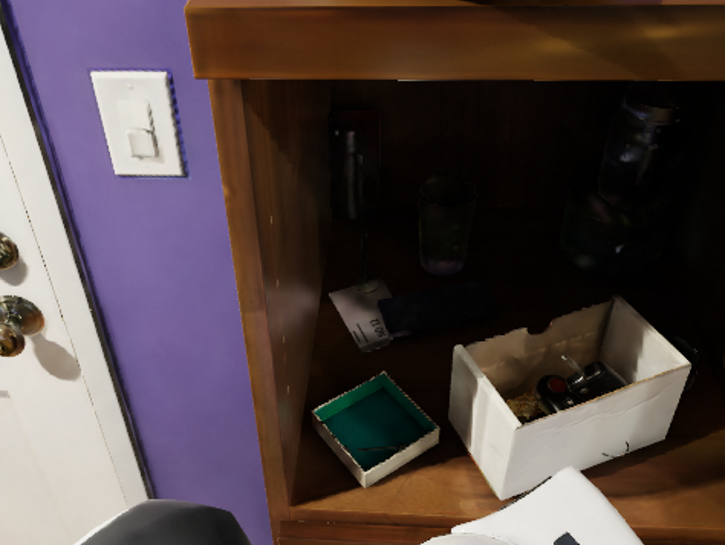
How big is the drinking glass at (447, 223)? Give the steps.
True size ≈ 9.7 cm
Endpoints: (447, 173), (447, 275)
Apparent size = 275 - 173 = 102 px
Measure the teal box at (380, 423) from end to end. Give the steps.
True size ≈ 7.3 cm
Endpoints: (335, 452), (414, 402)
Apparent size = √((414 - 335)² + (452 - 402)²) = 93 px
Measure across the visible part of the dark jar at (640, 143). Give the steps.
True size ≈ 6.9 cm
Endpoints: (607, 135), (686, 154)
Apparent size = √((686 - 607)² + (154 - 135)²) = 81 px
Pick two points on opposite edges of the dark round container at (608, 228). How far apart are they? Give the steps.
True size ≈ 9.6 cm
Endpoints: (564, 211), (662, 250)
Apparent size = √((662 - 564)² + (250 - 211)²) = 105 px
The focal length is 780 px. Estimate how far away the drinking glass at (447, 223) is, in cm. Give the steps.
Distance = focal length · true size / apparent size = 780 · 9.7 / 102 = 74.2 cm
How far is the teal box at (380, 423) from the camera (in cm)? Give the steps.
Distance = focal length · true size / apparent size = 780 · 7.3 / 93 = 61.2 cm
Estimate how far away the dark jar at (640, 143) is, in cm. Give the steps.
Distance = focal length · true size / apparent size = 780 · 6.9 / 81 = 66.4 cm
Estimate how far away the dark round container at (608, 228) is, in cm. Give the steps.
Distance = focal length · true size / apparent size = 780 · 9.6 / 105 = 71.3 cm
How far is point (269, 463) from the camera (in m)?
0.529
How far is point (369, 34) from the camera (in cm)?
31.3
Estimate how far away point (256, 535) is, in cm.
132.1
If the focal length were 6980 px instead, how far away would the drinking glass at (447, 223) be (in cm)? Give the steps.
Distance = focal length · true size / apparent size = 6980 · 9.7 / 102 = 663.8 cm
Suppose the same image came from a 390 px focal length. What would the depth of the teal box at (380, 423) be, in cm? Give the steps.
Distance = focal length · true size / apparent size = 390 · 7.3 / 93 = 30.6 cm
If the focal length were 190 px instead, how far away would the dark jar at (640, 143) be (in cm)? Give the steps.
Distance = focal length · true size / apparent size = 190 · 6.9 / 81 = 16.2 cm
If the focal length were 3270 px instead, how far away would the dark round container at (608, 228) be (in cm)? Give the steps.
Distance = focal length · true size / apparent size = 3270 · 9.6 / 105 = 299.0 cm
